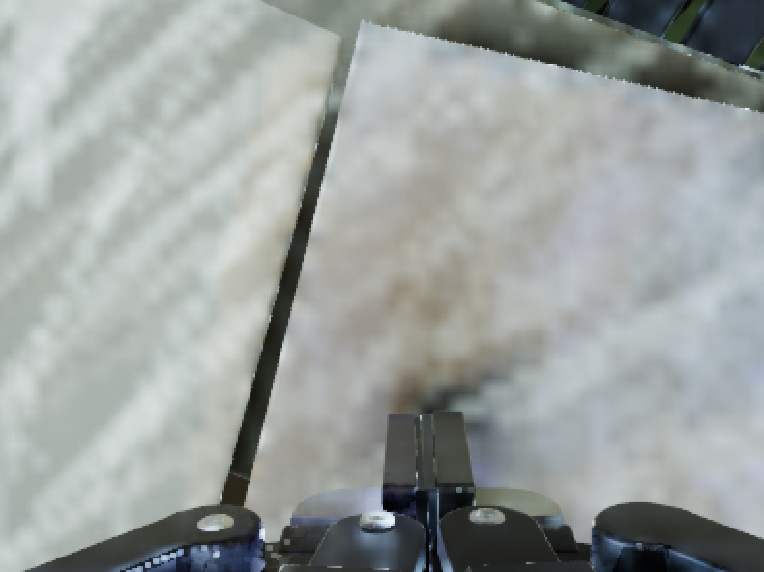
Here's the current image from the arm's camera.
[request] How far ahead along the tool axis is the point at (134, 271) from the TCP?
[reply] about 2.3 centimetres
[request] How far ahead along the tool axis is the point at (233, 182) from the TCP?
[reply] about 1.6 centimetres
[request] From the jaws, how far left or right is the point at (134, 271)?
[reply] 5.8 centimetres to the left
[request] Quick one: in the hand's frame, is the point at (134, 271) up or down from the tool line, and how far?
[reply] 3.4 centimetres up
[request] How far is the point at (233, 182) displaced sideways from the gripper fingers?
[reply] 3.6 centimetres to the left
